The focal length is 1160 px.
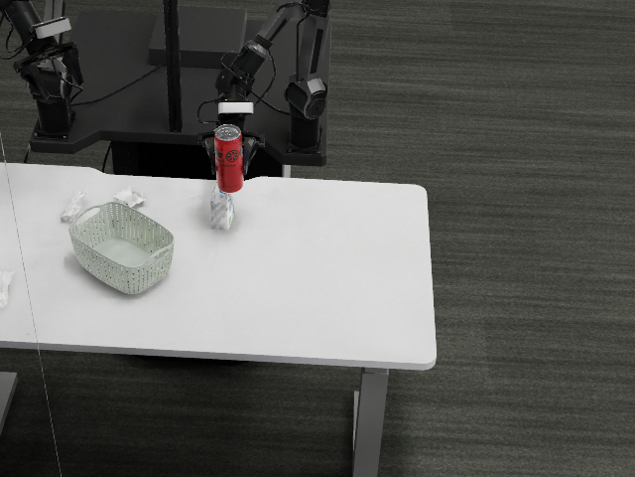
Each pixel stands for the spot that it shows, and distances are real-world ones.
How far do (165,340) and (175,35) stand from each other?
76.3cm

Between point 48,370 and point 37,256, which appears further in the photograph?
point 48,370

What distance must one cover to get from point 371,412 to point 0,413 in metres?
1.03

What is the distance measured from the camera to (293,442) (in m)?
3.11

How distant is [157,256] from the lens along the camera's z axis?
2.51 m

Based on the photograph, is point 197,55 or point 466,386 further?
point 466,386

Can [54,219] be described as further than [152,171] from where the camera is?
No

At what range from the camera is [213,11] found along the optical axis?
3.22m

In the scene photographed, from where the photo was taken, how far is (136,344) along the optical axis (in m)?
2.32

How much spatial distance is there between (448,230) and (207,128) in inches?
47.96

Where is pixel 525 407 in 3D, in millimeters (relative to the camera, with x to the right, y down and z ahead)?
(579, 471, 3242)

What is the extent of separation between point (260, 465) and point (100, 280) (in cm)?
83.4

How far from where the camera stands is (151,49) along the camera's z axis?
3.06 m

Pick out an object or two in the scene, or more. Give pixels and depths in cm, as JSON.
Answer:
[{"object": "white crumpled tissue", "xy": [0, 291], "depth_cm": 237.8}, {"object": "red drink can", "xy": [225, 141], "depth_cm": 238.9}, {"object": "green basket", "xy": [123, 267], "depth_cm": 235.5}]

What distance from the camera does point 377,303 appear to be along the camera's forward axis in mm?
2438

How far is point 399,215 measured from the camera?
2.67 metres

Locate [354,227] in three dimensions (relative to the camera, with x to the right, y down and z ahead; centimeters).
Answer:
(8.4, -2.6, 263.3)

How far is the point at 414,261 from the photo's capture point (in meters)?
2.55
